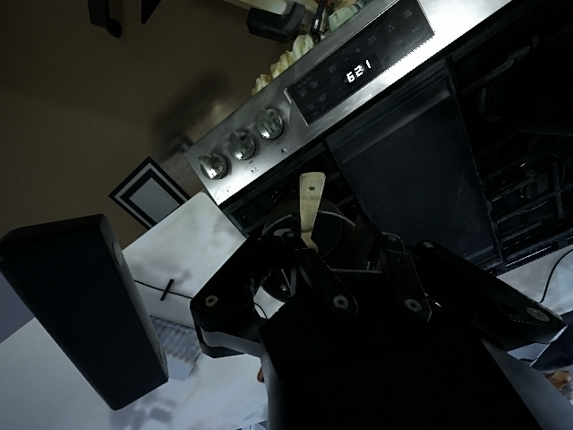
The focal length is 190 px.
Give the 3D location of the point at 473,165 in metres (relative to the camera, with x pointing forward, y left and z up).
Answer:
(0.390, -0.376, 0.100)

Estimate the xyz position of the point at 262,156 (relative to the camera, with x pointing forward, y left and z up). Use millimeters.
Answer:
(399, 49, 121)

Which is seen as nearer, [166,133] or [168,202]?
[166,133]

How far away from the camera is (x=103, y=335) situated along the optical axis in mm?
135

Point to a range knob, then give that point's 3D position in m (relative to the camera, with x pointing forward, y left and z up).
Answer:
(214,172), at (0.375, 0.140, 0.083)

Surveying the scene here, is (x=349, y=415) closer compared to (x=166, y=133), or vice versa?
(x=349, y=415)

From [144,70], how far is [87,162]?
2.362 feet

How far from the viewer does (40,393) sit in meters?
0.718

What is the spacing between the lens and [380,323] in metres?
0.069

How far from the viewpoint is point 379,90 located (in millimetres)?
351

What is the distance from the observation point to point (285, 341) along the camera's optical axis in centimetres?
6.4

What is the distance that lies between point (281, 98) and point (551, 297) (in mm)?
950

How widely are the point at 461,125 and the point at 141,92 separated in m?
1.499

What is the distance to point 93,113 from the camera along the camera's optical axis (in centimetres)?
116.1

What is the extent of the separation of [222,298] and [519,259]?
2.522ft

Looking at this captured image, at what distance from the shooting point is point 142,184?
1.331 m

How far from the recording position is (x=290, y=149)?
390 mm

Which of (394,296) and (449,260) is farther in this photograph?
(449,260)

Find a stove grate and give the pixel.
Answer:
[555, 195]
